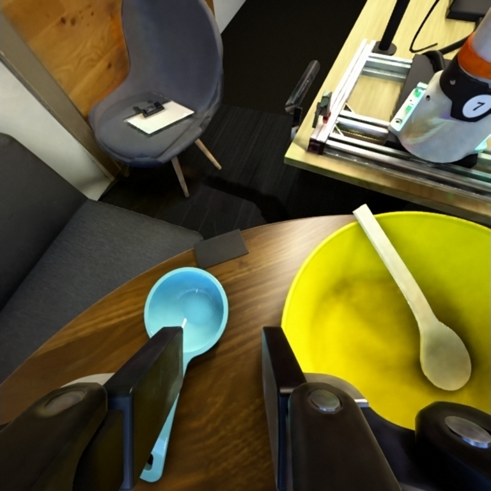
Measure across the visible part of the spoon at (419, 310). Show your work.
True size: about 14.6 cm
Edges: (368, 207), (458, 388)
Size in the image = sqrt((458 - 368)^2 + (388 - 207)^2) = 202 px
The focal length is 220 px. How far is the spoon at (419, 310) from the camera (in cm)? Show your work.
Depth = focal length * true size / size in the image = 220 * 14.6 / 202 = 15.9 cm
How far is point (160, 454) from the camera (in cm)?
14.8
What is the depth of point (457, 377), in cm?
15.9
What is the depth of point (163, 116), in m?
1.16
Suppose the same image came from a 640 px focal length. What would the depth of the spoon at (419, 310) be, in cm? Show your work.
Depth = focal length * true size / size in the image = 640 * 14.6 / 202 = 46.3 cm
